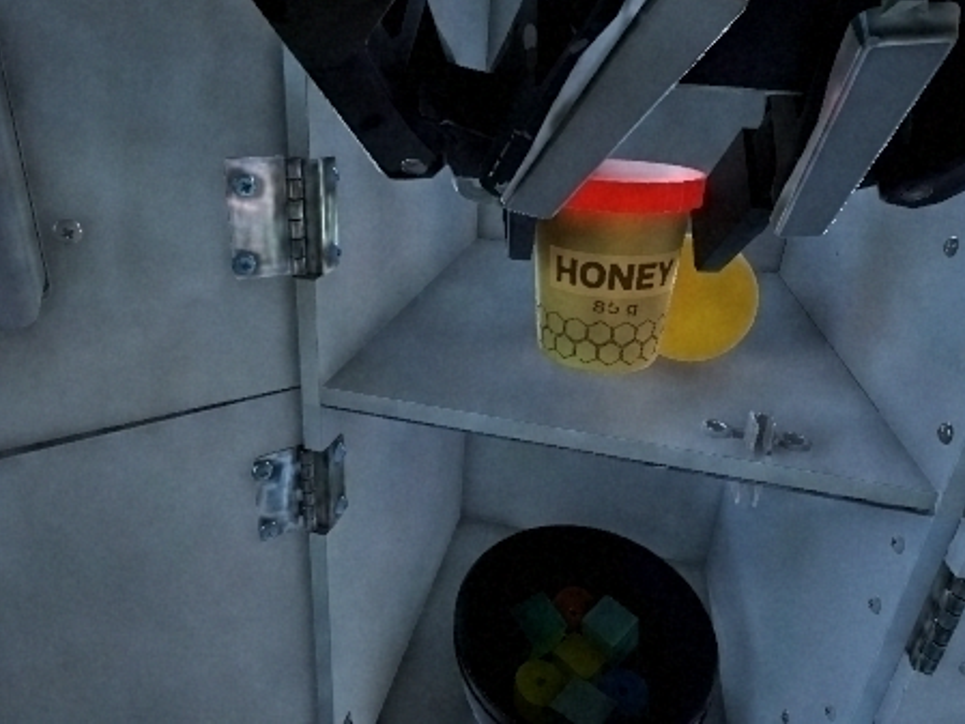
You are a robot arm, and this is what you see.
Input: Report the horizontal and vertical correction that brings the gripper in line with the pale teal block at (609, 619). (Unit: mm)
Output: Slide 63 millimeters to the right and 149 millimeters down.
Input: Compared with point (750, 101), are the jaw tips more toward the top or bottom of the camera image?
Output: The jaw tips are nearer the bottom of the camera image than point (750, 101).
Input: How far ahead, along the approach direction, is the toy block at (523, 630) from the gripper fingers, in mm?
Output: Close to 340 millimeters.
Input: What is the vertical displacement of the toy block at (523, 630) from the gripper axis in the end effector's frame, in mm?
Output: It's 157 millimeters down.
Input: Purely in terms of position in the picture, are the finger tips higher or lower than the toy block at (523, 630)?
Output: The finger tips are higher in the picture.
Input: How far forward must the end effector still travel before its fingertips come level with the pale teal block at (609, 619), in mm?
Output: About 334 millimeters along the axis.
